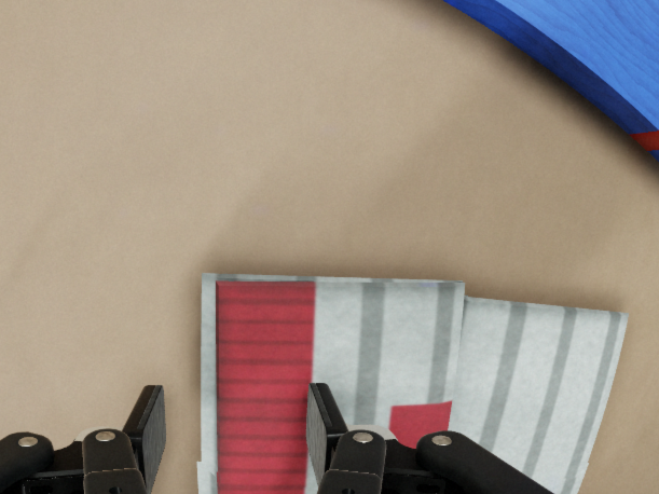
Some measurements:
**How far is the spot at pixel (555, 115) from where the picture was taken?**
183 millimeters

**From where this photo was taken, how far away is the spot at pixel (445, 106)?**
174 millimeters

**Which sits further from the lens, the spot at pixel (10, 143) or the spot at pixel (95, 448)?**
The spot at pixel (10, 143)

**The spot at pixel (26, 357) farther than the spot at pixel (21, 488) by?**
68 millimeters

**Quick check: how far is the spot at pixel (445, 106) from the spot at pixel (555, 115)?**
52 millimeters

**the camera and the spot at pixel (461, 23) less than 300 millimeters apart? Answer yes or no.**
Yes

